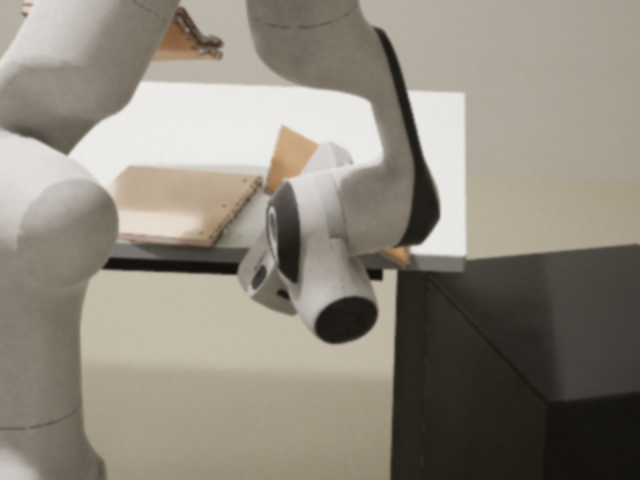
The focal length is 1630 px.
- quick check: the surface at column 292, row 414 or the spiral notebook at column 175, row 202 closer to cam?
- The spiral notebook at column 175, row 202.
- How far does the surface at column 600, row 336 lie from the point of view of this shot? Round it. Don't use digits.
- Two hundred fifty-one centimetres.
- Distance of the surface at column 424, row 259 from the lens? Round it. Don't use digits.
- Two hundred three centimetres.
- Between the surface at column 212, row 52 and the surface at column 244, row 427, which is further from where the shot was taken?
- The surface at column 244, row 427.
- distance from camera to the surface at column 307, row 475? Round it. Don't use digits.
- Three hundred two centimetres.
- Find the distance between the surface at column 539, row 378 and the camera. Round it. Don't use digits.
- Two hundred thirty-seven centimetres.
